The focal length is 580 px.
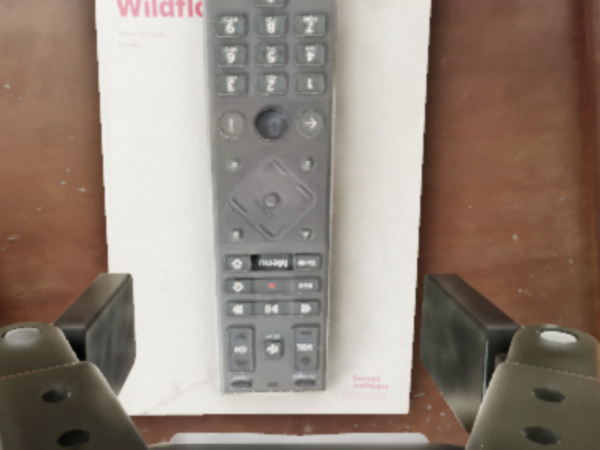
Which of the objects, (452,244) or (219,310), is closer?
(219,310)

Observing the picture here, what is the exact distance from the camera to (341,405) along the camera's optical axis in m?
0.25

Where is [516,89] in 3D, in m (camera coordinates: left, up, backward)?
(-0.085, 0.053, -0.235)

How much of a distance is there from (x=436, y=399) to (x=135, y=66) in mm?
188

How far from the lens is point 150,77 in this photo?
0.707 feet

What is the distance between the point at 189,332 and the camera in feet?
0.78

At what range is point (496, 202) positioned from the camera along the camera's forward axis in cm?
24.4

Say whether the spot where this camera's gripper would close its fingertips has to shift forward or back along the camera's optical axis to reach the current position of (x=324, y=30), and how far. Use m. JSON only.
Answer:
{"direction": "forward", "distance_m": 0.055}

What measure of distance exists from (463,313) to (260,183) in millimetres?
112

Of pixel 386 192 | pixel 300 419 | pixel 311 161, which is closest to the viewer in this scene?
pixel 311 161

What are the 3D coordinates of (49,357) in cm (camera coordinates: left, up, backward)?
(3.4, -1.8, -7.7)

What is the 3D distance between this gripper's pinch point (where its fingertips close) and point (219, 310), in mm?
84

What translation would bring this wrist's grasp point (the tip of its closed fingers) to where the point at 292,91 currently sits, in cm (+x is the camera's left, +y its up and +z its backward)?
(-0.3, 6.6, -6.0)

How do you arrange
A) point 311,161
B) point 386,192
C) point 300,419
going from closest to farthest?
point 311,161 < point 386,192 < point 300,419

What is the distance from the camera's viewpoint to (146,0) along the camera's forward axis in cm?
21.0

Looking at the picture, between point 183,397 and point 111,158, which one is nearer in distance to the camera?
point 111,158

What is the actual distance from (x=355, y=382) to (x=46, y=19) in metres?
0.19

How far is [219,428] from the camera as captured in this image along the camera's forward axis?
25.5 cm

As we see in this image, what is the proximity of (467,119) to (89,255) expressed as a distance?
0.533 ft

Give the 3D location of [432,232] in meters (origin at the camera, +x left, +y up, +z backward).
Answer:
(-0.054, -0.003, -0.244)

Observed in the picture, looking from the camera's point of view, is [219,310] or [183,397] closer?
[219,310]

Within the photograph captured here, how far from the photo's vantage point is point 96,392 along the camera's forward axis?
0.06 m

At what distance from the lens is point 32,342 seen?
0.08m

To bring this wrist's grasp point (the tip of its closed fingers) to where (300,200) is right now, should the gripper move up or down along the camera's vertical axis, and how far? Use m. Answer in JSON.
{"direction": "up", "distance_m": 0.029}

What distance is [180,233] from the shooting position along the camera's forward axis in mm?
228
